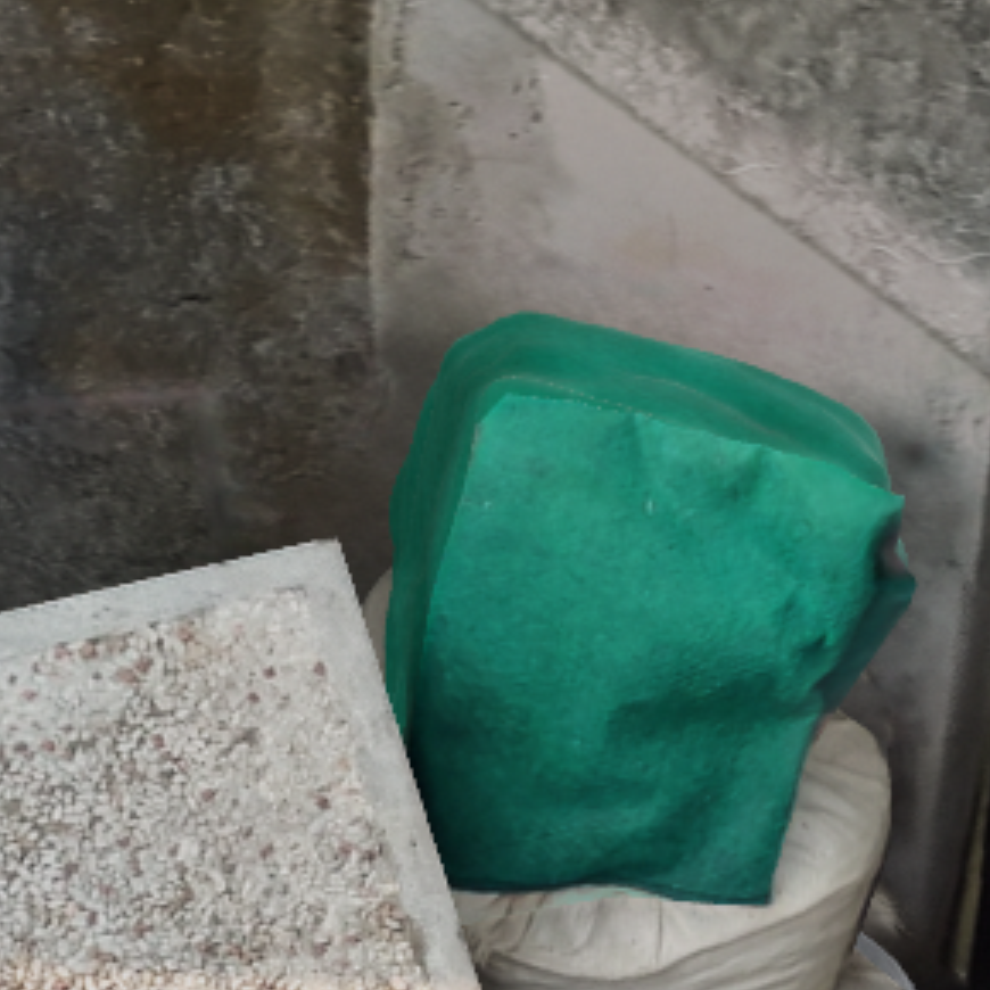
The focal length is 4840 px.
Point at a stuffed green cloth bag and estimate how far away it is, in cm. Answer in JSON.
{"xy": [681, 585], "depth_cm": 280.9}
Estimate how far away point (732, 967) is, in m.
2.943
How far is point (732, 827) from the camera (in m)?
2.900
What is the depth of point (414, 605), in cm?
292.8
